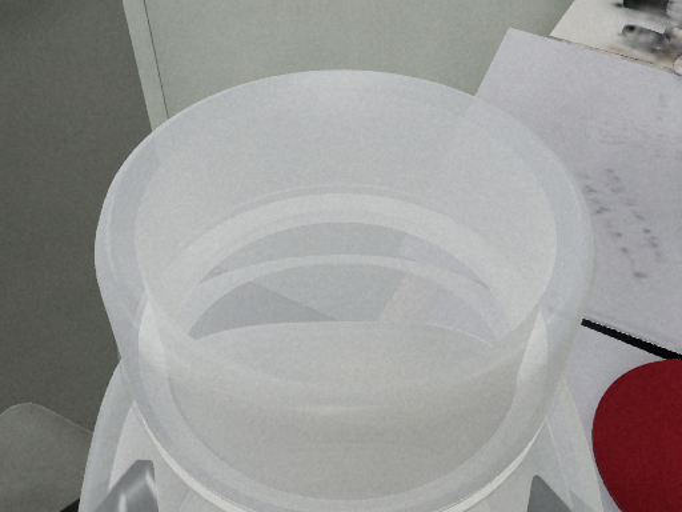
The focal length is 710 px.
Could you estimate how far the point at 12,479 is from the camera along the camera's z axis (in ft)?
2.72

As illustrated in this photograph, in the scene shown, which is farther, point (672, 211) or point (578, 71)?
point (578, 71)

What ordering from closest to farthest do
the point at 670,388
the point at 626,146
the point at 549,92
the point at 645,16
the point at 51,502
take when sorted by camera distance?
the point at 670,388
the point at 626,146
the point at 549,92
the point at 645,16
the point at 51,502

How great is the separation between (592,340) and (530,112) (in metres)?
0.17

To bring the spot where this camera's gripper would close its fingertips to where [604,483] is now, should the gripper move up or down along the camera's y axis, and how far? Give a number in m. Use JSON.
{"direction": "down", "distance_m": 0.042}

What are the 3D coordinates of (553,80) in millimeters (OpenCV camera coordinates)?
(130, -107, 434)

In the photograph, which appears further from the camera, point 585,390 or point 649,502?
point 585,390

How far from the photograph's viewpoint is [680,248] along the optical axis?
0.33 metres

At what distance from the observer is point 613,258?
32.9 centimetres

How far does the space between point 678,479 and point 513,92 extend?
248mm

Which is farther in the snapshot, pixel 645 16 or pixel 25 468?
pixel 25 468

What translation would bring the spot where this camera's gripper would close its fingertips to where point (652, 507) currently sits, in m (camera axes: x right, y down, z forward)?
(0.107, 0.048, 0.133)

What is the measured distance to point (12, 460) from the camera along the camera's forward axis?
2.768 ft

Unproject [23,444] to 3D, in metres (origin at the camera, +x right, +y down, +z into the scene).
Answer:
(-0.383, 0.227, 0.858)

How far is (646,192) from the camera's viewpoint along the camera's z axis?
0.36m

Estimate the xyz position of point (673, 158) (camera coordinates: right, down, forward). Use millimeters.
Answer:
(179, -53, 383)

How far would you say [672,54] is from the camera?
0.46 meters

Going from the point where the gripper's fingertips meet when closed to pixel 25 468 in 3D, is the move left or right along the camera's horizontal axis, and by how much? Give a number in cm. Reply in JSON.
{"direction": "left", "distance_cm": 37.1}

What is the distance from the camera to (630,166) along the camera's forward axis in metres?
0.38

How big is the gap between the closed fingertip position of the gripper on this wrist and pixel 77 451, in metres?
0.83

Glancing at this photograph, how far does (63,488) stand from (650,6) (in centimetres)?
76.6

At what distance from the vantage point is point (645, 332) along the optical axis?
299mm

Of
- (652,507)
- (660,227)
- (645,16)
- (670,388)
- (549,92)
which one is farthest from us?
(645,16)

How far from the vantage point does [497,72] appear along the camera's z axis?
0.44 metres

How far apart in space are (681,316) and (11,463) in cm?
78.9

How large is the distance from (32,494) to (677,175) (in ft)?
2.49
